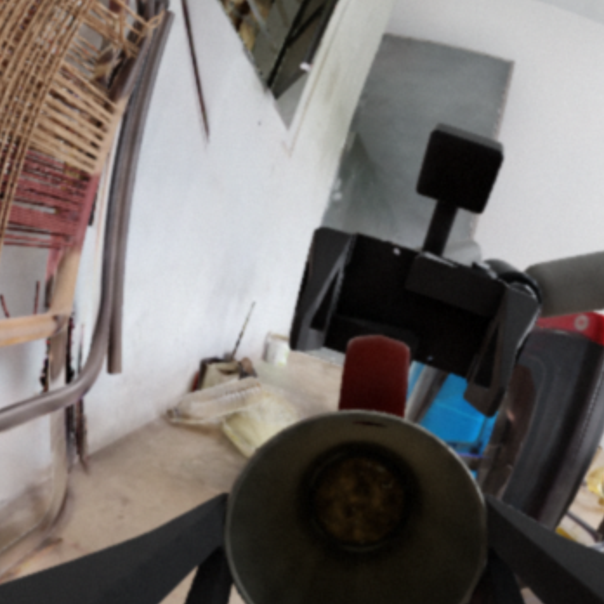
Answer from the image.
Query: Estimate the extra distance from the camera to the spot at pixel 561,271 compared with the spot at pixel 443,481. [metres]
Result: 0.218 m
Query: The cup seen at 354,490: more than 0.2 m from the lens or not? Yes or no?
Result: no
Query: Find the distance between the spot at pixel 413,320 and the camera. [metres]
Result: 0.239 m
